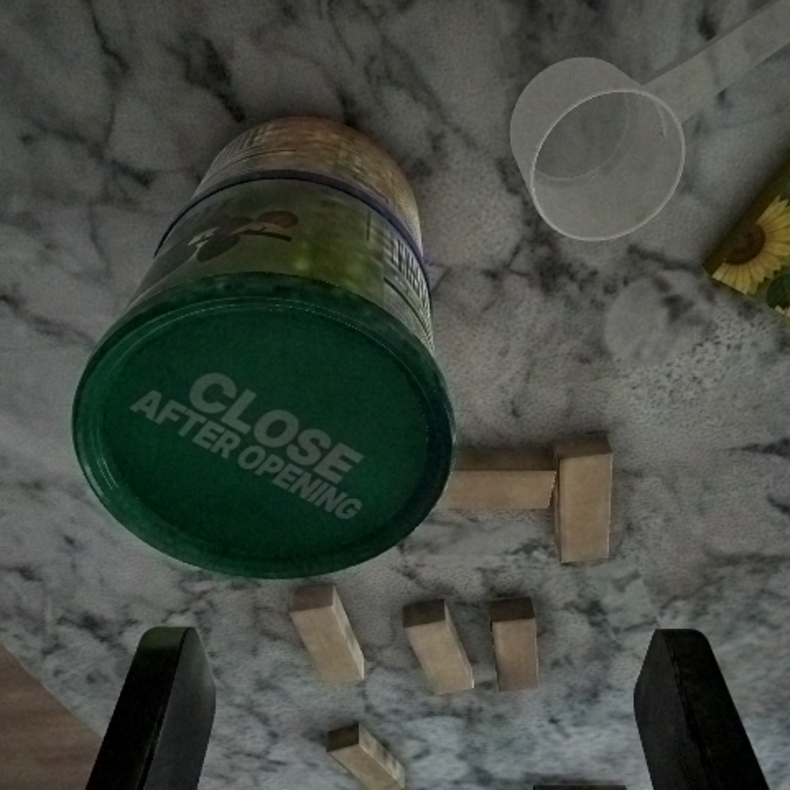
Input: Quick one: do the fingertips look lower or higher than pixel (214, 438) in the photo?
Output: Lower
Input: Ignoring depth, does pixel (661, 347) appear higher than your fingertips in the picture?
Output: Yes
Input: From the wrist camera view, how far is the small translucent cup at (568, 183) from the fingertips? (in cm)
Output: About 19.4 cm
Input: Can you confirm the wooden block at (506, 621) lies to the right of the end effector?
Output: Yes
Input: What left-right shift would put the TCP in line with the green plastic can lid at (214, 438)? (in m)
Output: 0.047 m to the left
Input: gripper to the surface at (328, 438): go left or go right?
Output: Left
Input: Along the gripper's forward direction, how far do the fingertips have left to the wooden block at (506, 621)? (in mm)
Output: About 174 mm
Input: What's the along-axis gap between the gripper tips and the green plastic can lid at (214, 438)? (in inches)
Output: About 2.1 in
